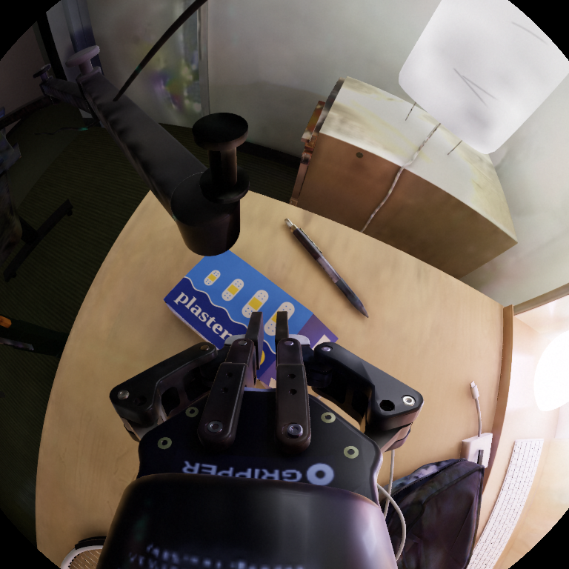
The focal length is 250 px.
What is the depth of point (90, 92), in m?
0.106
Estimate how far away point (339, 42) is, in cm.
61.1
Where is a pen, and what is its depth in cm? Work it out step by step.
Pixel: (297, 230)
Edge pixels: (286, 218), (368, 316)
Size in the image = √((368 − 286)² + (316 − 218)²) = 128 px
True size ≈ 13.9 cm
Depth = focal length × true size ÷ size in the image = 250 × 13.9 ÷ 128 = 27.1 cm
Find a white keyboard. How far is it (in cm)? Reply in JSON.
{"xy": [517, 444], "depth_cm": 19.4}
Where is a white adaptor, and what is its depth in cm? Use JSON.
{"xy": [472, 449], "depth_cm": 20.0}
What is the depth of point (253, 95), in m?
0.950
